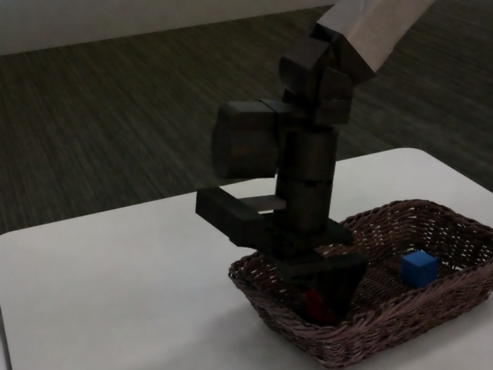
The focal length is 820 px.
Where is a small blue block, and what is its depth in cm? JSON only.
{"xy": [420, 264], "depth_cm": 92.7}
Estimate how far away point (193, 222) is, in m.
1.165
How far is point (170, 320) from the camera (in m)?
0.939
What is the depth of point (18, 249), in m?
1.119
